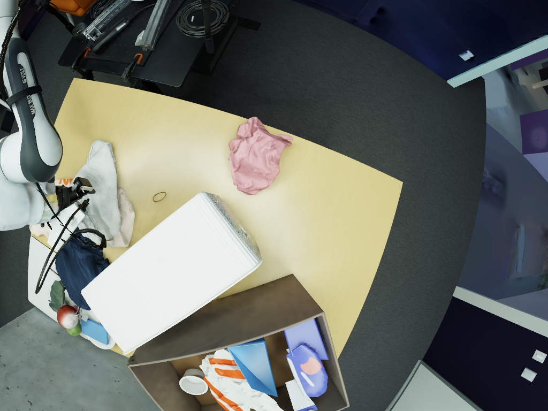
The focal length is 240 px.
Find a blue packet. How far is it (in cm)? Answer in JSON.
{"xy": [304, 358], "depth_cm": 45.2}
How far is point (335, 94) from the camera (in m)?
1.461
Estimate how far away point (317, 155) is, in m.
0.699
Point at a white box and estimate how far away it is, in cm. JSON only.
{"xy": [168, 254], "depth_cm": 38.0}
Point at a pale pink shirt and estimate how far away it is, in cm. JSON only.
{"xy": [126, 235], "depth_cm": 61.2}
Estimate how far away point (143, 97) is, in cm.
60.9
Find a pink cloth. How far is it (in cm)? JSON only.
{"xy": [259, 165], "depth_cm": 56.5}
